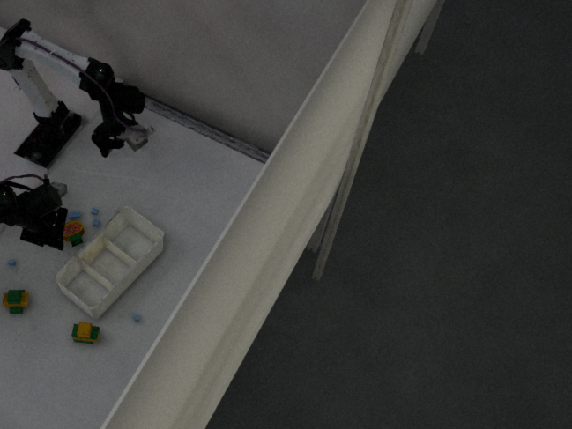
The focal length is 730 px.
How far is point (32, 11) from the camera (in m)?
2.285
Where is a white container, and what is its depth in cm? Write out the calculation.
Location: (132, 247)
Edge pixels: (72, 300), (150, 222)
Span in pixels = √((150 - 72)² + (300 - 222)²) = 110 px
Real span ≈ 29.1 cm
Depth = focal length × real span / span in pixels = 730 × 29.1 / 110 = 193.1 cm
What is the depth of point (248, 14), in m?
1.851
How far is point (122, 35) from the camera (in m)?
2.161
